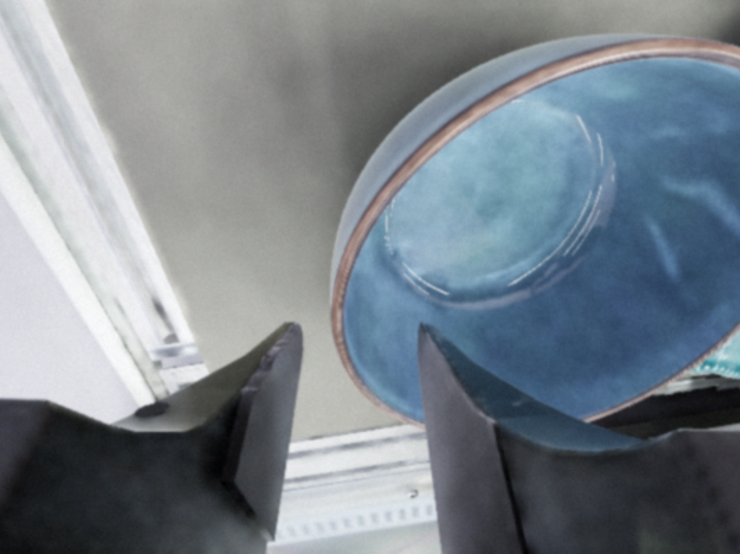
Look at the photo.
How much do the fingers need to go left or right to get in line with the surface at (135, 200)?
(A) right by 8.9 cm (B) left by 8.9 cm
(B)
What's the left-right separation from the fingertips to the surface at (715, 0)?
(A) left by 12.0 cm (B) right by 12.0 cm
(B)
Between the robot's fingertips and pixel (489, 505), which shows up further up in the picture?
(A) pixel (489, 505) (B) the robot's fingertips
(B)
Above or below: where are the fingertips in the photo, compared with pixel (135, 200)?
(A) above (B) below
(B)
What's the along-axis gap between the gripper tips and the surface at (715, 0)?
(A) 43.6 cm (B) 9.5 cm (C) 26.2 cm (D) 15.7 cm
(B)
